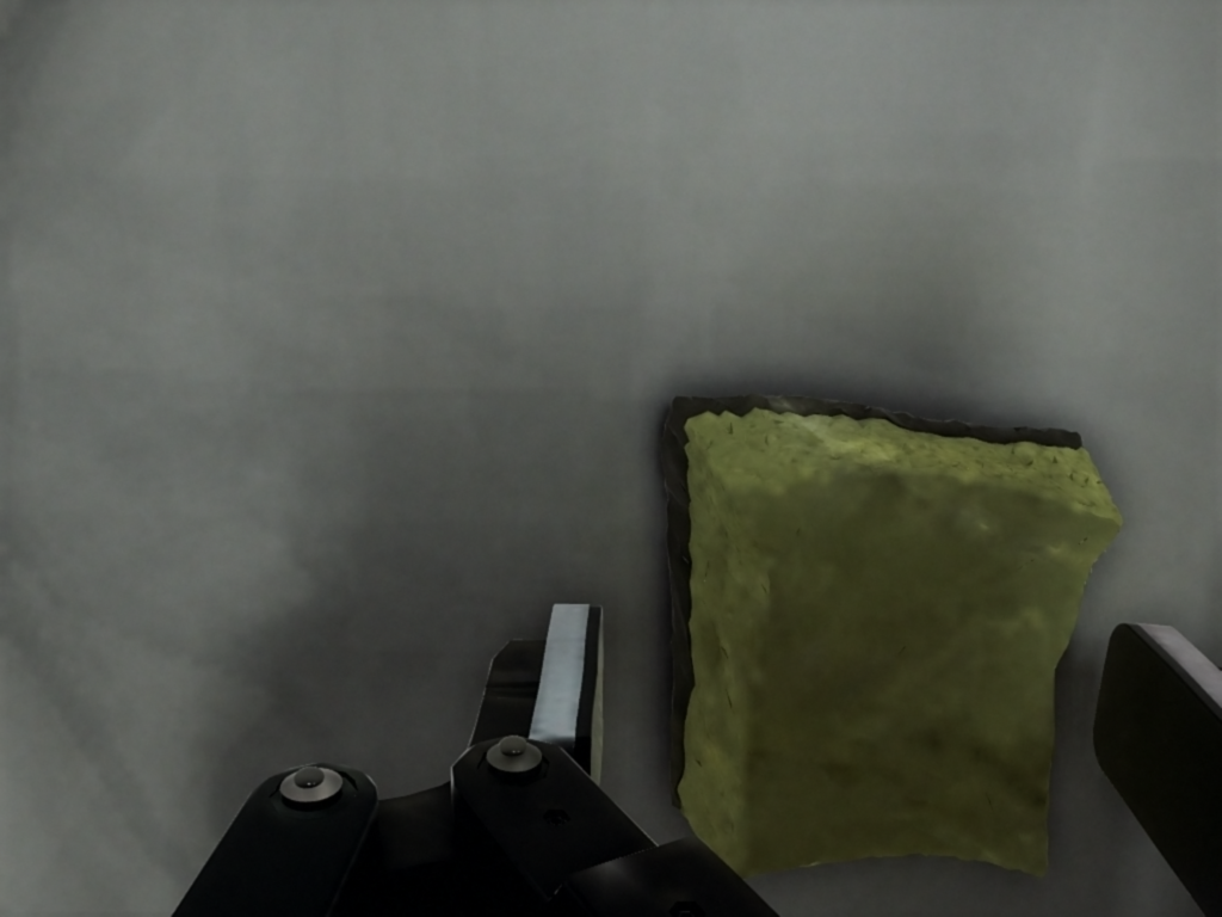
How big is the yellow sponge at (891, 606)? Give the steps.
Real size ≈ 6.3 cm
Edge pixels: (891, 411), (892, 855)
Apparent size = √((892 − 891)² + (855 − 411)²) = 444 px
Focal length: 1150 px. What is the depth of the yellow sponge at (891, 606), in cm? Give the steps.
Depth = focal length × real size ÷ apparent size = 1150 × 6.3 ÷ 444 = 16.3 cm
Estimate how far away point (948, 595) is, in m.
0.15
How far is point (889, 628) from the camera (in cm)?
15.4
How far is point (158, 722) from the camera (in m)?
0.18
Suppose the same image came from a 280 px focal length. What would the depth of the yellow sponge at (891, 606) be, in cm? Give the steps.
Depth = focal length × real size ÷ apparent size = 280 × 6.3 ÷ 444 = 4.0 cm
